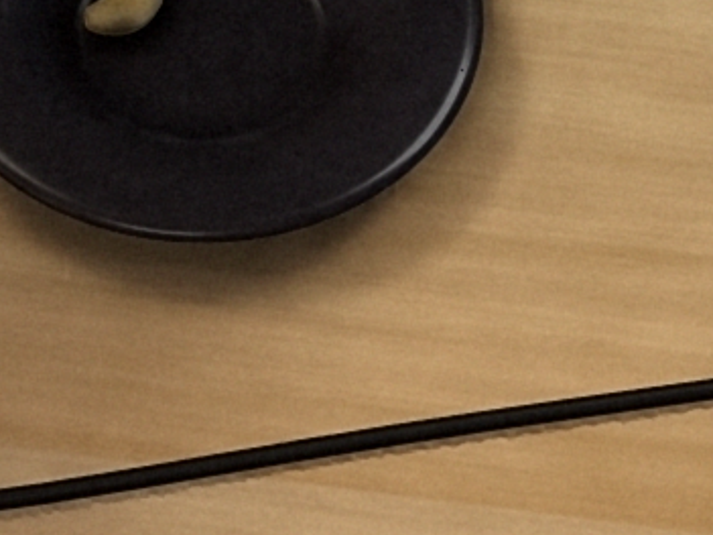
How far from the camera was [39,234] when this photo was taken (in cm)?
65.8

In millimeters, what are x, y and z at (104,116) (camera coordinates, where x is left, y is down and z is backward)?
(49, -29, -658)

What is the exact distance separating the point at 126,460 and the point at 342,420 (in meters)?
0.042

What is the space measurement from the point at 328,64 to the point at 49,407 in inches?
3.62

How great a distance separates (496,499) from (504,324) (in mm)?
38

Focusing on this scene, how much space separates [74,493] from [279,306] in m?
0.058

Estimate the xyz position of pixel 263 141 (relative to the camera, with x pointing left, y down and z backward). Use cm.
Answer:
(1.8, -2.4, -65.3)

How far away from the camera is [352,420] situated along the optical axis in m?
0.639

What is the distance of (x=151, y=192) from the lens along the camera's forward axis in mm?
642

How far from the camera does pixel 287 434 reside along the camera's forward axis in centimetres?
63.7

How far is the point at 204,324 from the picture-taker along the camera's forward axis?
0.649 meters

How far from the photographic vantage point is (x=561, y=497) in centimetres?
63.3

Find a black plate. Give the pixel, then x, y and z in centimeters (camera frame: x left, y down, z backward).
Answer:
(210, 110), at (2.9, -3.1, -66.7)

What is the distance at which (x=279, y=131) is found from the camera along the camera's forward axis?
25.85 inches

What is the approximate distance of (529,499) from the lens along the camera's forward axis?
2.074 ft
